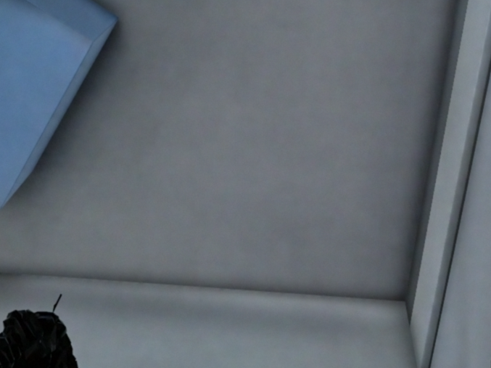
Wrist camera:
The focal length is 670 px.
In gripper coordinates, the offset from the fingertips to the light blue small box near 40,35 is 66 millimetres left, 13 millimetres up and 104 millimetres forward.
